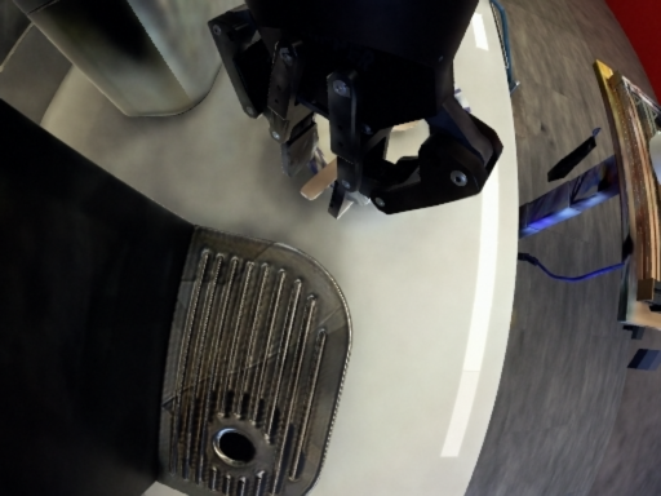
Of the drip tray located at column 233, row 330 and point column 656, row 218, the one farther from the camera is point column 656, row 218.
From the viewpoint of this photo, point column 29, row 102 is 22.3 centimetres away.
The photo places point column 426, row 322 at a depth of 21.8 centimetres.
